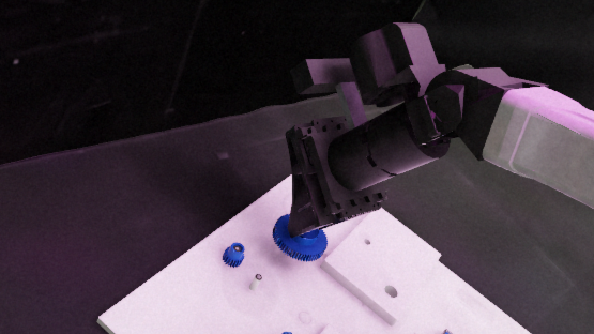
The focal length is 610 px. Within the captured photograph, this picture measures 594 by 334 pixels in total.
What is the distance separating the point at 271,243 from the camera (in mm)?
701

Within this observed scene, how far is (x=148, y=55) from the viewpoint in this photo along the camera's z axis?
1.353 metres

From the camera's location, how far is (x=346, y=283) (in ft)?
2.273

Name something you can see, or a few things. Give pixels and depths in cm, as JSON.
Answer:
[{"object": "blue disc gear", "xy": [304, 249], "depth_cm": 65.0}, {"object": "small blue cylindrical component", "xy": [233, 259], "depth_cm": 64.8}]

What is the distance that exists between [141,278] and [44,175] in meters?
0.158

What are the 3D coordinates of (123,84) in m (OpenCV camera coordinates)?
(-0.382, -0.183, 1.347)

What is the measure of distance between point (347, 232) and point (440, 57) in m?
1.426

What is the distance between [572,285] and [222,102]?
1051mm

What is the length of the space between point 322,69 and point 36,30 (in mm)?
686

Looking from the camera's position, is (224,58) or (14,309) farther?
(224,58)

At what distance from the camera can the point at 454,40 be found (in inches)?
78.91

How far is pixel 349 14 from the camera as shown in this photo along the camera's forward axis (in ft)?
5.646

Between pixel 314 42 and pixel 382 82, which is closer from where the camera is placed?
pixel 382 82

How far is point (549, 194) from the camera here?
3.513ft

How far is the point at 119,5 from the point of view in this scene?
3.832 ft

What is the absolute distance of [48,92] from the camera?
117.3 cm

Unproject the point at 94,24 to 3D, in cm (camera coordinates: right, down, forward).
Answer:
(-38.0, -26.9, 114.8)

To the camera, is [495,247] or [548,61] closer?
[495,247]
